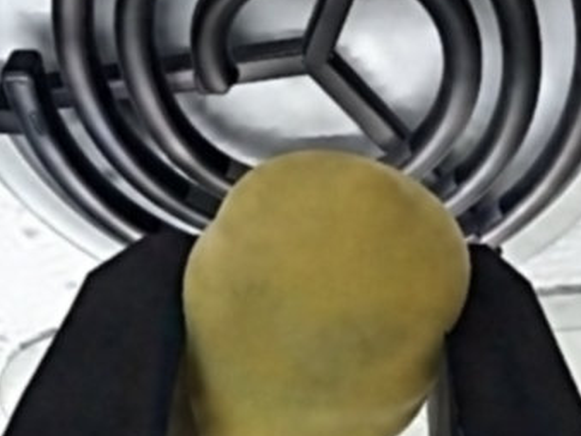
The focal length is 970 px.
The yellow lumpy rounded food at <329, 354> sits 10.3 centimeters from the camera.
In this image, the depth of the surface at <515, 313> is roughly 11.3 centimeters.
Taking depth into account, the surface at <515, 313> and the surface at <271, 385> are 3.0 centimeters apart.
